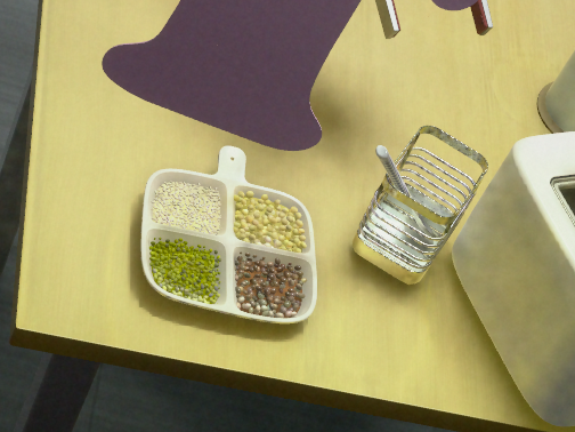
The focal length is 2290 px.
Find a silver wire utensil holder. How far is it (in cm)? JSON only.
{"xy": [388, 223], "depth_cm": 206.5}
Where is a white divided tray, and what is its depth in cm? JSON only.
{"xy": [227, 176], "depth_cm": 209.2}
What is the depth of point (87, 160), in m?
2.081
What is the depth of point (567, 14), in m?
2.450
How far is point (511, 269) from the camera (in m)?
2.043
